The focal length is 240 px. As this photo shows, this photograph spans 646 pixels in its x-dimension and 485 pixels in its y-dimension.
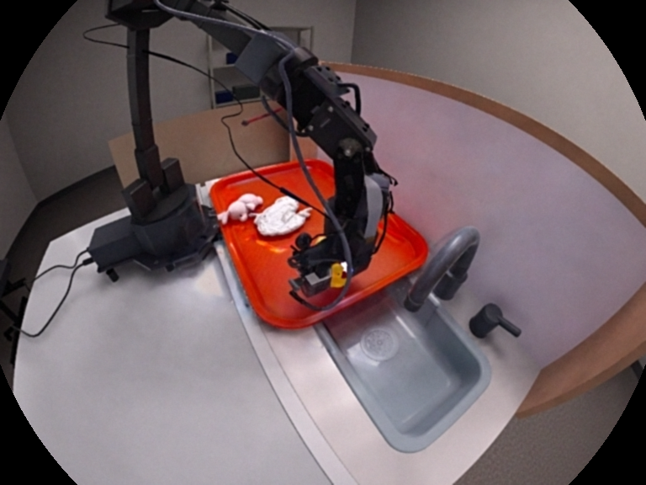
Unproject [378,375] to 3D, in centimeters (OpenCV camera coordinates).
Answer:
(7.8, 18.7, 29.1)

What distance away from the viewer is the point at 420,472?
0.15 metres

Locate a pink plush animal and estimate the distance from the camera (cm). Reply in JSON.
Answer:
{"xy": [233, 210], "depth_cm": 39.4}

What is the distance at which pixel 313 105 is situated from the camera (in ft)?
0.50

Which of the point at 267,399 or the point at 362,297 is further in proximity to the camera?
the point at 362,297

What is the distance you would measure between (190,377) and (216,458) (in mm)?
102

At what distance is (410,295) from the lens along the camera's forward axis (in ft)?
0.75

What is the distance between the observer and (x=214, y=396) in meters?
0.21

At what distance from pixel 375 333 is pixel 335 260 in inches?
6.98

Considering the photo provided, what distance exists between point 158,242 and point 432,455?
1.471 ft

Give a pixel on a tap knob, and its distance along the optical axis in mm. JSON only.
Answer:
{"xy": [476, 324], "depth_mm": 270}

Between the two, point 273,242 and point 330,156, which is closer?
point 330,156

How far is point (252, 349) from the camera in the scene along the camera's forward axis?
260 mm

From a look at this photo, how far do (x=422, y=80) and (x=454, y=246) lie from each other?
25.6 cm

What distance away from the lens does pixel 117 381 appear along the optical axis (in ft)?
0.62

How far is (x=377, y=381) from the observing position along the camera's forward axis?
0.28 m

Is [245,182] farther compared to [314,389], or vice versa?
[245,182]

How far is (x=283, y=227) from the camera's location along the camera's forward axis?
0.38m

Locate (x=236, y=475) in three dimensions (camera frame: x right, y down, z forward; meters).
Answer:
(-0.088, 0.237, 0.147)
